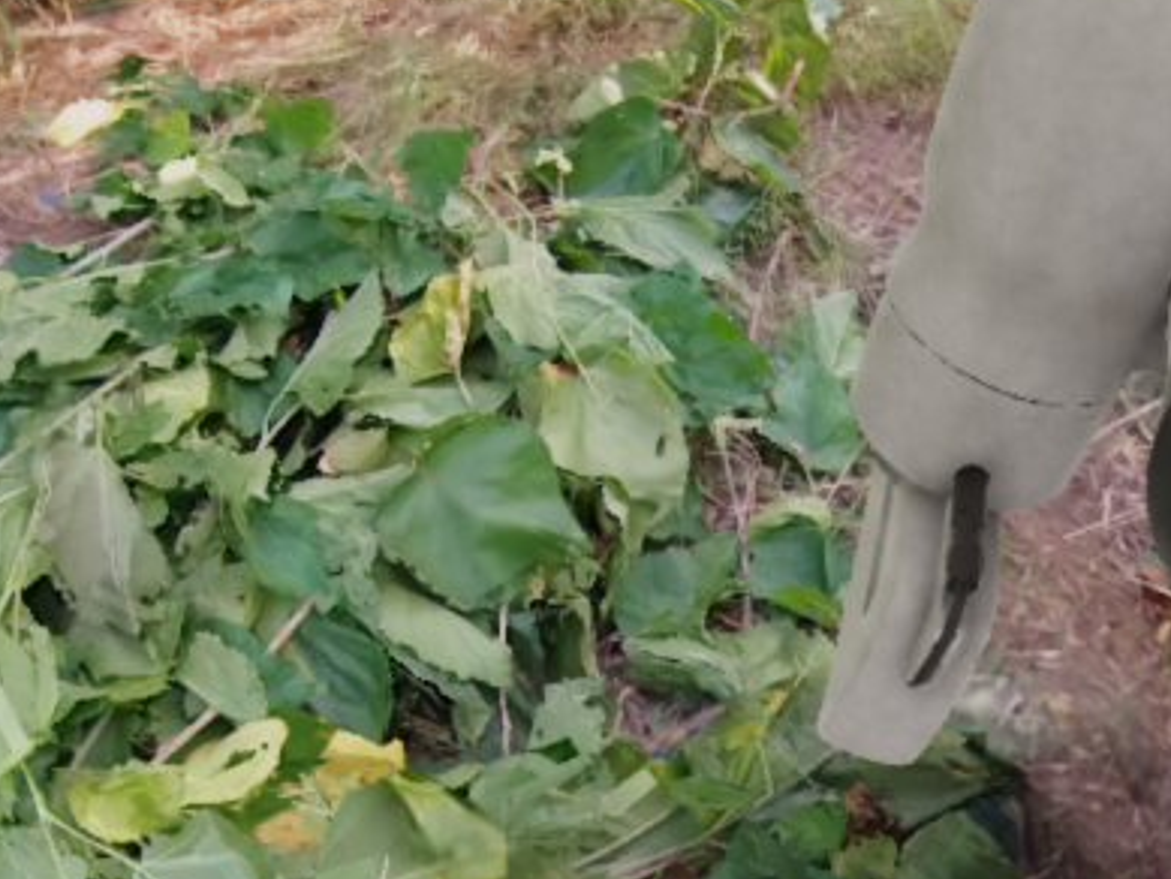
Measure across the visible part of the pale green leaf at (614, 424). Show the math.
Real span ≈ 12.3 cm
Opposite edges: (545, 400), (689, 450)
Apparent span = sqrt((689 - 545)^2 + (450 - 400)^2) = 152 px
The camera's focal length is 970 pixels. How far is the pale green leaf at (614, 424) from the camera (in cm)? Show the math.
Depth = focal length * real span / apparent span = 970 * 12.3 / 152 = 78.5 cm
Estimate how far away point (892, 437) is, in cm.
29.0
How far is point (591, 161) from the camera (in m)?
1.23
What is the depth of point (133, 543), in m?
0.62
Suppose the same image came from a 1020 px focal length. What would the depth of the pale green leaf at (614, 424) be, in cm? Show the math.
Depth = focal length * real span / apparent span = 1020 * 12.3 / 152 = 82.5 cm
